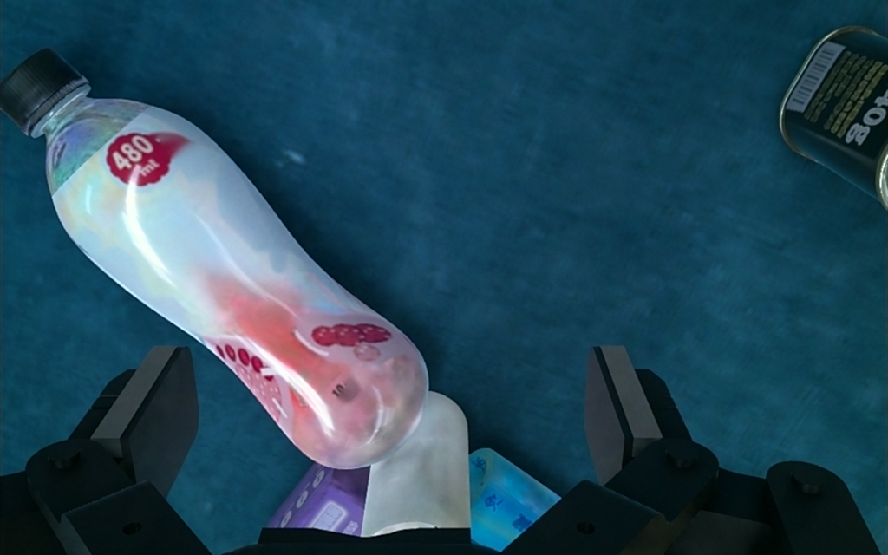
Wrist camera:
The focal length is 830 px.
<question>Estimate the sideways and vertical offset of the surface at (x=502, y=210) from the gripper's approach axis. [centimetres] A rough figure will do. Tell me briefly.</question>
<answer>It's 4 cm to the right and 3 cm down.</answer>
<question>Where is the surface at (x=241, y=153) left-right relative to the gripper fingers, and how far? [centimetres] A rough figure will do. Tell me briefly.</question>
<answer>8 cm to the left or so.</answer>
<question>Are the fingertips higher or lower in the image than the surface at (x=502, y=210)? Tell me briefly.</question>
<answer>In the image, the fingertips appear lower than the surface at (x=502, y=210).</answer>
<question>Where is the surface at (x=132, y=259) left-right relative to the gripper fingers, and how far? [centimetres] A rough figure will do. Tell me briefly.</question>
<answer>11 cm to the left or so.</answer>
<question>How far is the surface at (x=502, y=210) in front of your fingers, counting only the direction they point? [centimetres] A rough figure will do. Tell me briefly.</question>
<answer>19 cm from the fingertips.</answer>
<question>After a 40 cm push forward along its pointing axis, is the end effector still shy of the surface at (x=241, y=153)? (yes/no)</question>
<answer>no</answer>
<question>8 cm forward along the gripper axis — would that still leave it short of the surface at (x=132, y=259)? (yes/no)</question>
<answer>yes</answer>
